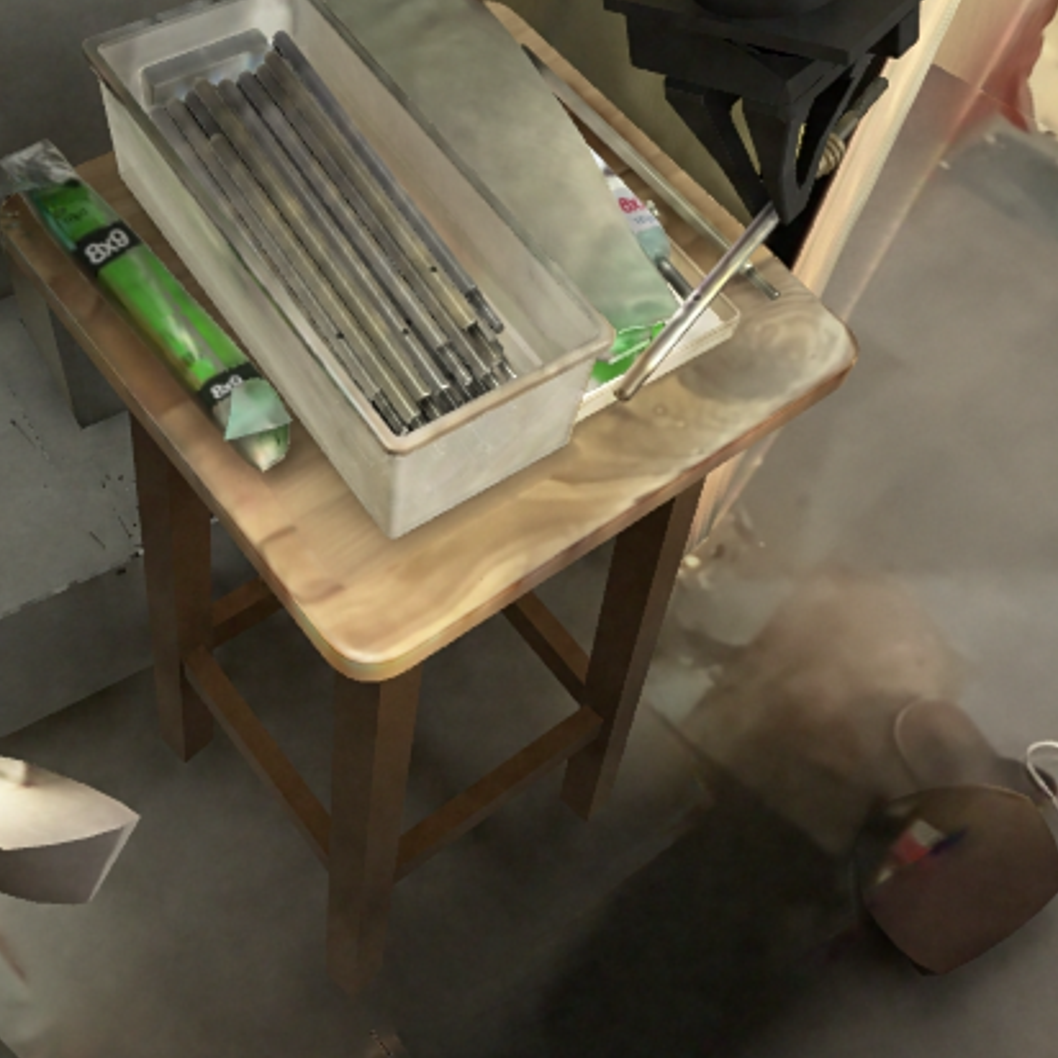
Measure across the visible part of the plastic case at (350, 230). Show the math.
True span: about 27.3 cm
Edge pixels: (184, 5), (525, 467)
Span in the image = sqrt((525 - 184)^2 + (467 - 5)^2) = 574 px
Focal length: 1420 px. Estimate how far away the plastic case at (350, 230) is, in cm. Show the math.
Depth = focal length * true span / span in the image = 1420 * 27.3 / 574 = 67.5 cm
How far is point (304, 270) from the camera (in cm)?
62.9
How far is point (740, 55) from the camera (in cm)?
49.9
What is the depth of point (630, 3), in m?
0.512
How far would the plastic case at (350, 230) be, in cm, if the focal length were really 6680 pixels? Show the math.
Depth = focal length * true span / span in the image = 6680 * 27.3 / 574 = 317.7 cm
